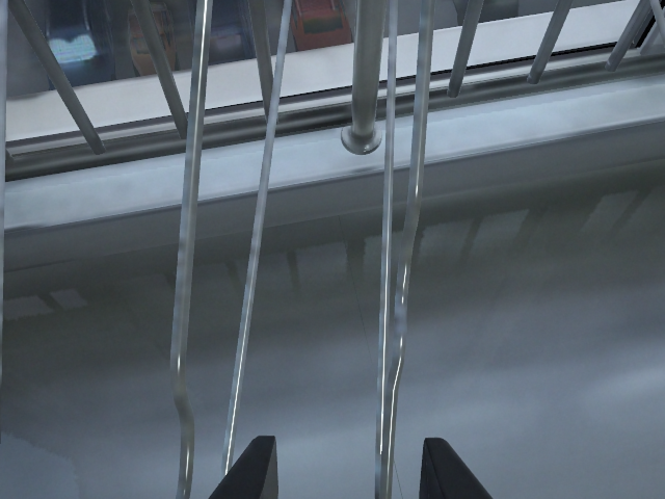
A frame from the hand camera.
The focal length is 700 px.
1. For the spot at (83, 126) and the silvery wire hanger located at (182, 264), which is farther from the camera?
spot at (83, 126)
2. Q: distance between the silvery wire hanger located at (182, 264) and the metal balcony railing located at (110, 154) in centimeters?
100.4
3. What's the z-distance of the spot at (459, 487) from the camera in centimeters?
8.8
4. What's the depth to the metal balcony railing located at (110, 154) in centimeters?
106.3
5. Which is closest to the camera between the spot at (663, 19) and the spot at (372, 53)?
spot at (663, 19)
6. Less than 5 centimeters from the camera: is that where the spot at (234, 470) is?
no
